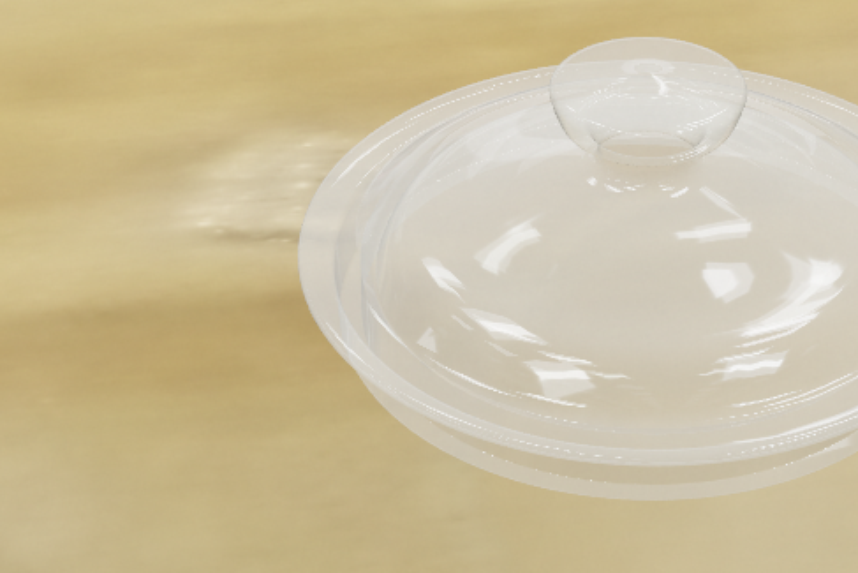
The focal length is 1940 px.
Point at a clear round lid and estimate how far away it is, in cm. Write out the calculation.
Position in the image: (629, 342)
Endpoints: (560, 491), (722, 56)
Size in the image = sqrt((722 - 560)^2 + (491 - 56)^2) = 464 px
Real size: about 6.0 cm
Depth = focal length * real size / size in the image = 1940 * 6.0 / 464 = 25.1 cm
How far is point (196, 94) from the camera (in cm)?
31.7
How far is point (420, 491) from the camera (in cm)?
23.4
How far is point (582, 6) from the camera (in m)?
0.34
